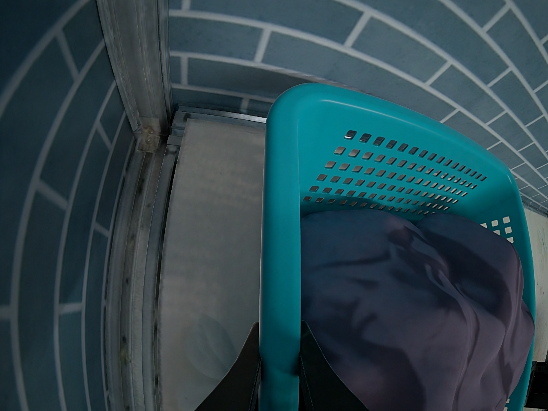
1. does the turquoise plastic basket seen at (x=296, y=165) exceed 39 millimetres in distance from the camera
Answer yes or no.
Yes
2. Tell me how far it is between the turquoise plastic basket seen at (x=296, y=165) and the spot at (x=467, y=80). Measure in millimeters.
219 millimetres
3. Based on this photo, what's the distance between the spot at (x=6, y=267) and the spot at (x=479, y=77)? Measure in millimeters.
356 millimetres
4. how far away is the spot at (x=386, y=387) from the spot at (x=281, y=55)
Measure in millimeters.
225 millimetres
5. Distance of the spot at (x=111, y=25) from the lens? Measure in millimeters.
105 millimetres
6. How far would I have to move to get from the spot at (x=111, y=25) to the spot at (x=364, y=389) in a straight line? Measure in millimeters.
243 millimetres
